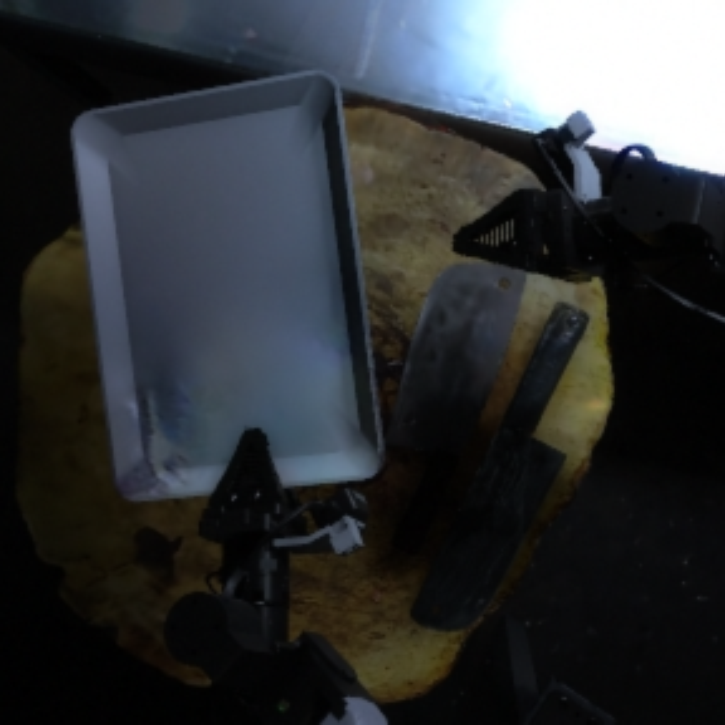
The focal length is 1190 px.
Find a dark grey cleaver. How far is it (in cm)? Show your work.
Position in the image: (507, 487)
Edge pixels: (483, 459), (548, 489)
Apparent size = √((548 − 483)² + (489 − 459)²) = 72 px
Physical size ≈ 7.8 cm
Distance = focal length × physical size / apparent size = 1190 × 7.8 / 72 = 128.9 cm
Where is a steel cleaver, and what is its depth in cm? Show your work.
Position in the image: (444, 341)
Edge pixels: (397, 389), (480, 417)
Apparent size = √((480 − 397)² + (417 − 389)²) = 88 px
Physical size ≈ 9.3 cm
Distance = focal length × physical size / apparent size = 1190 × 9.3 / 88 = 125.8 cm
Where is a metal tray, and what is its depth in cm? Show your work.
Position in the image: (232, 265)
Edge pixels: (202, 91), (244, 430)
Apparent size = √((244 − 202)² + (430 − 91)²) = 342 px
Physical size ≈ 30.1 cm
Distance = focal length × physical size / apparent size = 1190 × 30.1 / 342 = 104.7 cm
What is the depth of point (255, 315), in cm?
105.4
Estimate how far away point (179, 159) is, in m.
1.066
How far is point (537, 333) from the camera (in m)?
1.288
